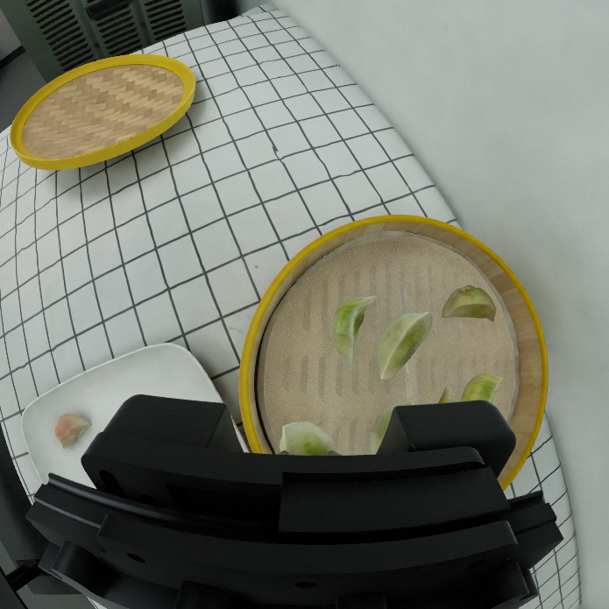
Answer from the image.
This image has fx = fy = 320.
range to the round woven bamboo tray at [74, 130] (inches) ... 11.2
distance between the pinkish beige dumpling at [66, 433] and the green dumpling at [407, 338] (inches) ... 12.6
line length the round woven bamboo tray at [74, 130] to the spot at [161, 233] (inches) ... 8.3
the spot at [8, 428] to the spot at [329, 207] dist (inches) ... 17.9
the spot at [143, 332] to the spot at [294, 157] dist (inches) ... 9.5
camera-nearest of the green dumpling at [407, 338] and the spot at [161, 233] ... green dumpling at [407, 338]
